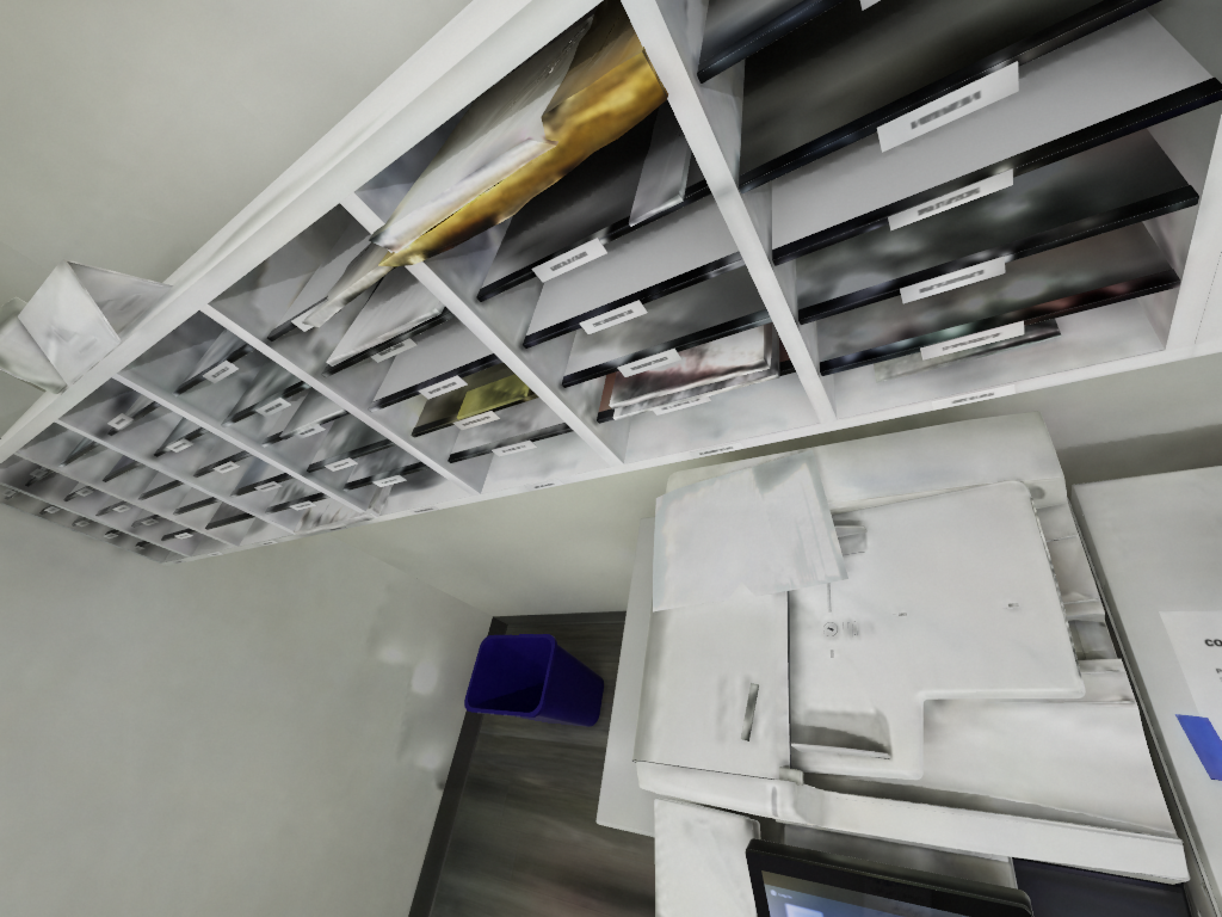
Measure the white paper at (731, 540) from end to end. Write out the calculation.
Actual span ≈ 27.4 cm
Edges: (652, 562), (830, 514)
Span in the image = √((830 - 652)² + (562 - 514)²) = 184 px
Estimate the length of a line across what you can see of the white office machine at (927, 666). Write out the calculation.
Actual span ≈ 50.5 cm
Edges: (907, 841), (957, 421)
Span in the image = √((957 - 907)² + (841 - 421)²) = 423 px
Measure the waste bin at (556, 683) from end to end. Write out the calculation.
Actual span ≈ 50.0 cm
Edges: (473, 668), (603, 686)
Span in the image = √((603 - 473)² + (686 - 668)²) = 131 px
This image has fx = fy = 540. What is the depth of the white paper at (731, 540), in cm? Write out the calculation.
Distance = focal length · actual span / span in the image = 540 · 27.4 / 184 = 80.4 cm
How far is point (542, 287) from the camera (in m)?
0.571
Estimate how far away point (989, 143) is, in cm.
33.5
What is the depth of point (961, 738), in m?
0.631
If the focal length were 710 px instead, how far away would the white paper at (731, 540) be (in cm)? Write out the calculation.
Distance = focal length · actual span / span in the image = 710 · 27.4 / 184 = 105.7 cm
